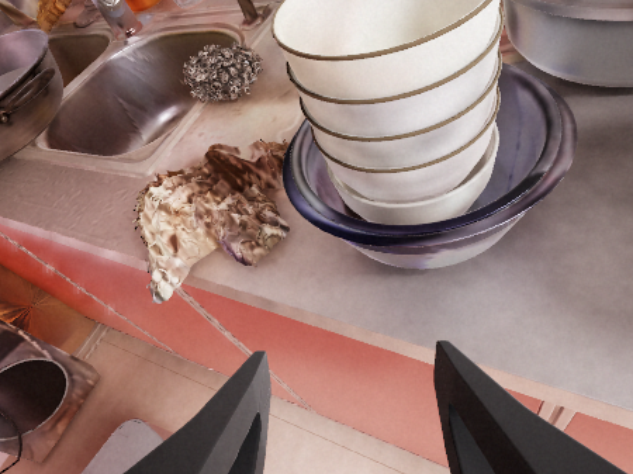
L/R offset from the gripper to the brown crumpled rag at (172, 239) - Left: 6 inches.
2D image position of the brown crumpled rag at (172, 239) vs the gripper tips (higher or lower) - Higher.
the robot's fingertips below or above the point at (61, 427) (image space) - Above.
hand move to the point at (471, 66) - Right: 2 inches, up: 2 inches and forward: 5 inches.
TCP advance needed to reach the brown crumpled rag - 9 inches.
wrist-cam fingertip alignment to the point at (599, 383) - Right: 6 inches and down: 4 inches.
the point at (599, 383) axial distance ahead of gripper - 3 inches.
